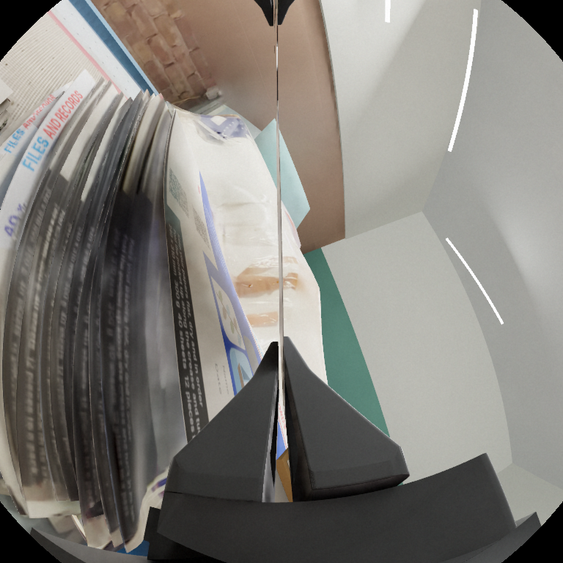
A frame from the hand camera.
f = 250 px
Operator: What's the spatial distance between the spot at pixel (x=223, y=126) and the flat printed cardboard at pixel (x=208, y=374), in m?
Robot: 0.863 m
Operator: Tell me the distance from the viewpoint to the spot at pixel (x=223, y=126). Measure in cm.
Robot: 74.2 cm
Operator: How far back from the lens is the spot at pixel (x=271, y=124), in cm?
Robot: 129.1 cm
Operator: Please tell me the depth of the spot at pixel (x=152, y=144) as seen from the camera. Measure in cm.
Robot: 23.0 cm
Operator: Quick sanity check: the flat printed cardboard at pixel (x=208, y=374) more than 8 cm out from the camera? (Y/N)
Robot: Y
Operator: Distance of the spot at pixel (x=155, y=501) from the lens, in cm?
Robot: 12.0 cm
